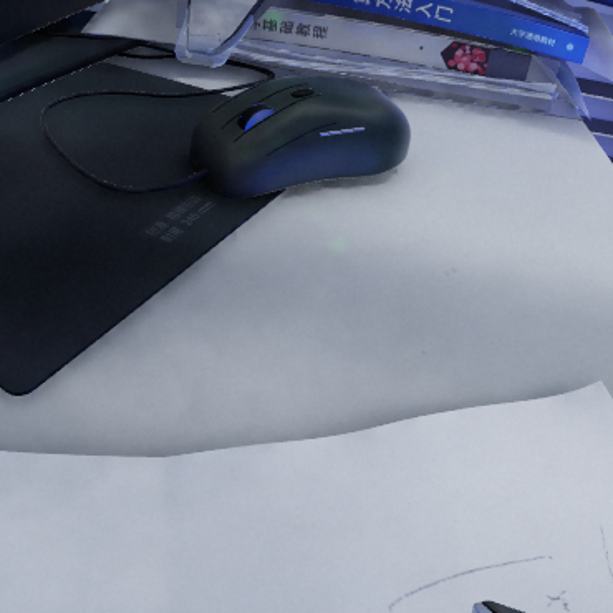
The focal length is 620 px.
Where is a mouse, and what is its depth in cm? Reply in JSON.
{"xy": [246, 143], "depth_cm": 28.2}
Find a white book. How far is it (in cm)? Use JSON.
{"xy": [285, 27], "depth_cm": 40.3}
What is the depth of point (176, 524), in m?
0.149
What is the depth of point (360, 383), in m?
0.201
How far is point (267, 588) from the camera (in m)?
0.135
